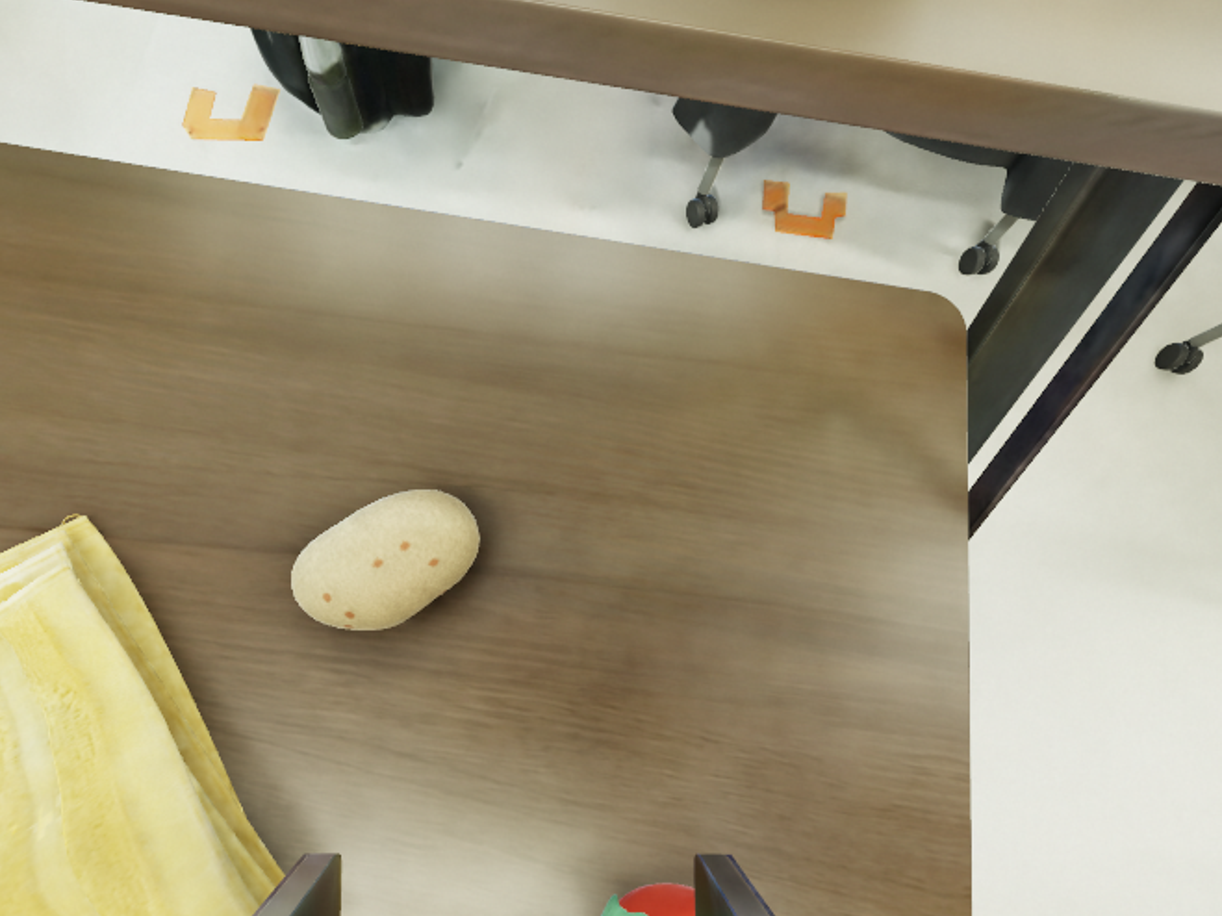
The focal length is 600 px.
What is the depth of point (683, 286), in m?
0.255
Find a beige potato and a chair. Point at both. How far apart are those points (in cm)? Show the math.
Beige potato: pixel (373, 564), depth ≈ 18.8 cm
Chair: pixel (1191, 351), depth ≈ 102.8 cm
Gap in the image plane ≈ 121.0 cm
Depth gap = 102.8 - 18.8 = 84.0 cm
Distance = √(gap in the image plane² + depth gap²) = √(121.0² + 84.0²) = 147.3 cm
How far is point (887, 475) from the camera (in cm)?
23.9
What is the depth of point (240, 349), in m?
0.241
